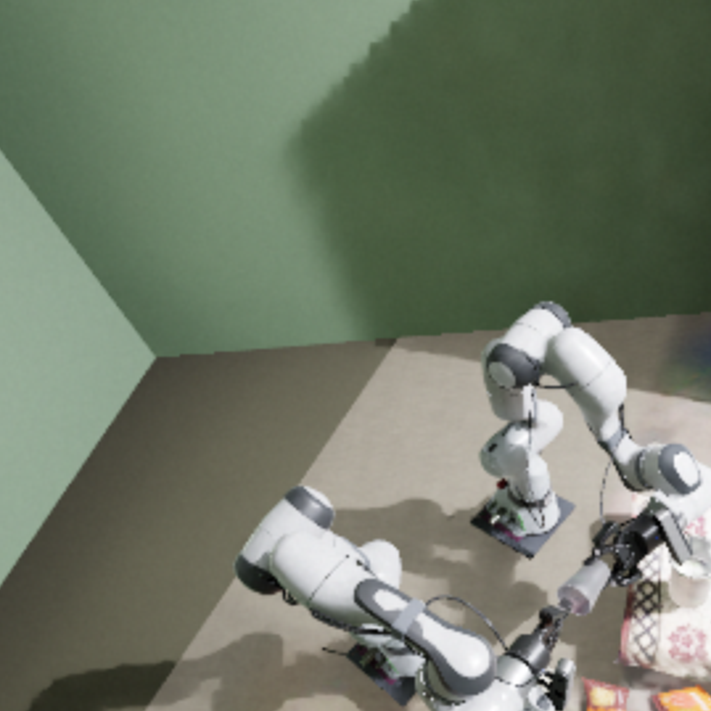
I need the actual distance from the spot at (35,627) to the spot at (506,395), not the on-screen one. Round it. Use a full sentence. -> The estimated distance from the spot at (506,395) to the spot at (35,627) is 1.9 metres.
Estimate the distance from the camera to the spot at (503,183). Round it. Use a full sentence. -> The spot at (503,183) is at a depth of 2.3 metres.
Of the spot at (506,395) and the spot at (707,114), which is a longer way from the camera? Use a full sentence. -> Between the spot at (506,395) and the spot at (707,114), the greater distance from the camera belongs to the spot at (707,114).
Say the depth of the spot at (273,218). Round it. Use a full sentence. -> From the viewpoint of this photo, the spot at (273,218) is 2.6 metres away.
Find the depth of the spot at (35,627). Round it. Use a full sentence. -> Seen from the camera, the spot at (35,627) lies at a depth of 2.2 metres.
